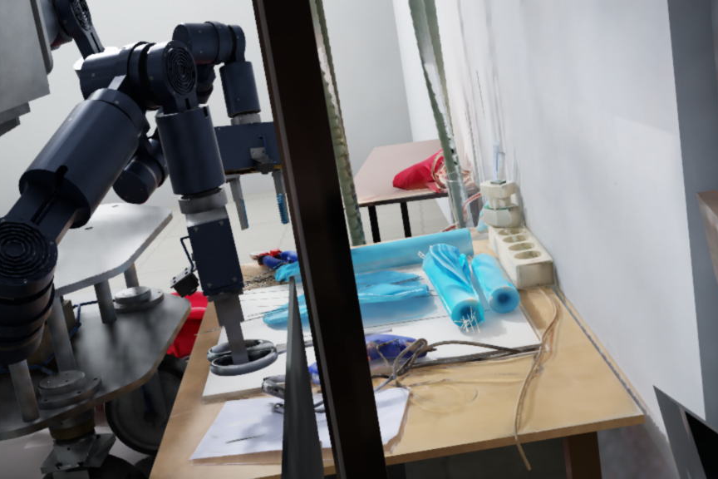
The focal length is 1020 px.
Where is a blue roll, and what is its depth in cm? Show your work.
Position in the image: (437, 264)
Opposite edges: (439, 297), (470, 280)
Apparent span = √((470 − 439)² + (297 − 280)²) = 35 px
Actual span ≈ 4.7 cm
Depth = focal length × actual span ÷ apparent span = 1020 × 4.7 ÷ 35 = 137.0 cm
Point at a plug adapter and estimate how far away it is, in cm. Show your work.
Position in the image: (504, 212)
Opposite edges: (497, 178), (503, 226)
Apparent span = √((503 − 497)² + (226 − 178)²) = 48 px
Actual span ≈ 7.4 cm
Depth = focal length × actual span ÷ apparent span = 1020 × 7.4 ÷ 48 = 157.2 cm
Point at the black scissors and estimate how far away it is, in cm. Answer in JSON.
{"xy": [260, 350], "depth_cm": 110.1}
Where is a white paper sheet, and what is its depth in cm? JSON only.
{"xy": [240, 426], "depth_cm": 108.2}
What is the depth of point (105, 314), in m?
1.483
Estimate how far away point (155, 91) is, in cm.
102.7
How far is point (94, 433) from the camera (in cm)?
124.7
